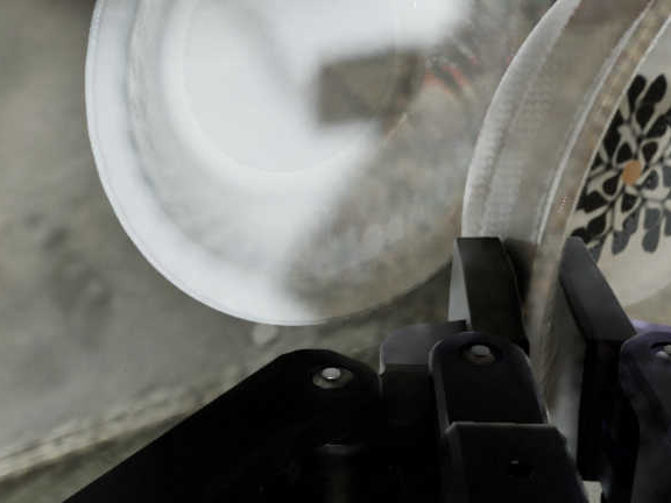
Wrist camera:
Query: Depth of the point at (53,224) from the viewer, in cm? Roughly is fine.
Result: Looks like 37 centimetres.
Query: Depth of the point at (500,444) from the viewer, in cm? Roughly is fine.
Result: 10 centimetres.
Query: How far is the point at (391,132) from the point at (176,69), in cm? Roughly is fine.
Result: About 10 centimetres.
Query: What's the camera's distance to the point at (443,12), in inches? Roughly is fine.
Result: About 16 inches.
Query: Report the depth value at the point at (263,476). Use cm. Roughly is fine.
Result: I'd estimate 11 centimetres.
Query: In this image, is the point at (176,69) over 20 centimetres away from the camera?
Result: yep
